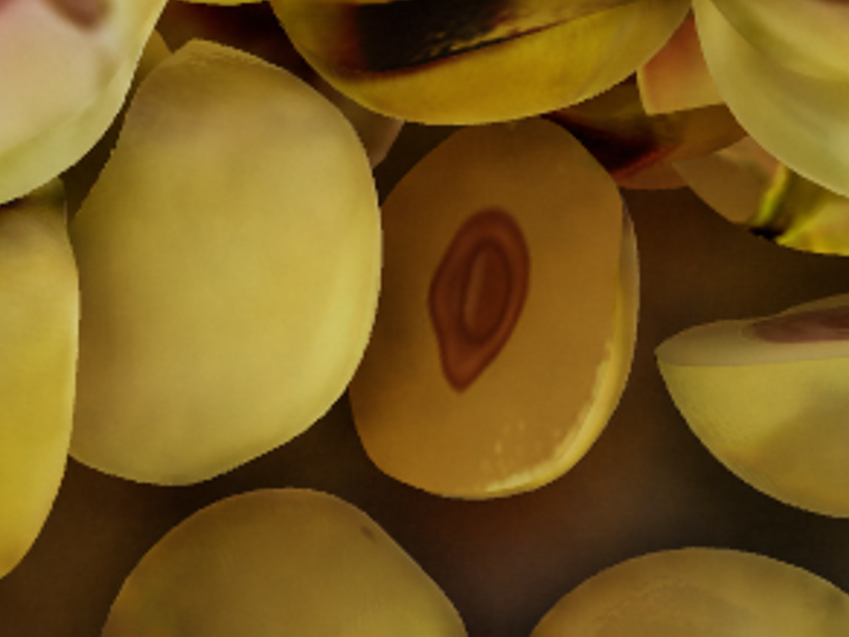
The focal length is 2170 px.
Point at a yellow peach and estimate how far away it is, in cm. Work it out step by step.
Position in the image: (231, 254)
Edges: (223, 47), (223, 471)
Size in the image = 471 − 47 = 424 px
Real size ≈ 6.7 cm
Depth = focal length × real size ÷ size in the image = 2170 × 6.7 ÷ 424 = 34.3 cm
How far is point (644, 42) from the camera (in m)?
0.337
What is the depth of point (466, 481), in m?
0.338
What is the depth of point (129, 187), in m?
0.320
